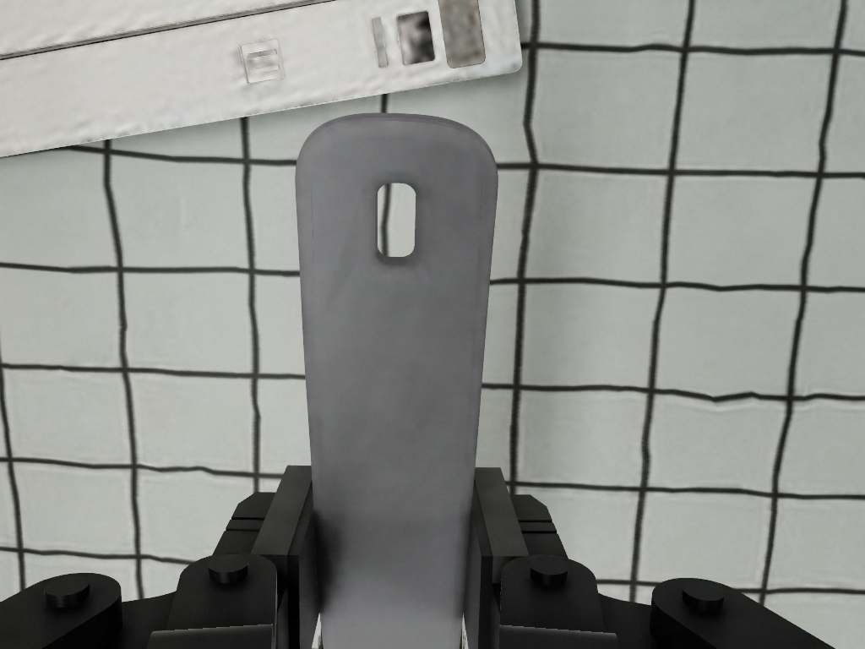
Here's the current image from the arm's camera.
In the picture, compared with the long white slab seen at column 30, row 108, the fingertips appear lower.
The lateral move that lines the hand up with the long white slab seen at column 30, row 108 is 4.5 in to the left.
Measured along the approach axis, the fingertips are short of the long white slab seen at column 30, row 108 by 5.7 in.
